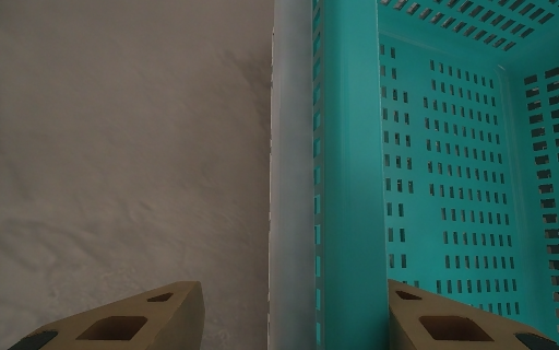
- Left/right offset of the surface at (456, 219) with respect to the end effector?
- 11.2 cm right.
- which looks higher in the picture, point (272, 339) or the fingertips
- The fingertips.
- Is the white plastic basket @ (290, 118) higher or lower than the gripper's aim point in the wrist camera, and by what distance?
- 4.1 cm up.
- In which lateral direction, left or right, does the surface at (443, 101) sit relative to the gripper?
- Right.
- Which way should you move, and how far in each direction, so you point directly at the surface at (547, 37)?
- 18.8 cm right, 4.8 cm up.
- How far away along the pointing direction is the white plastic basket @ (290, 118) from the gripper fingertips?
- About 3.1 cm.
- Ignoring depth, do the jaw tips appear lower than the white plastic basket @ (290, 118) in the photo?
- Yes.
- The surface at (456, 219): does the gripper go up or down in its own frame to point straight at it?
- Down.
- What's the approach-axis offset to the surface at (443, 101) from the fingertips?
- About 17.9 cm.
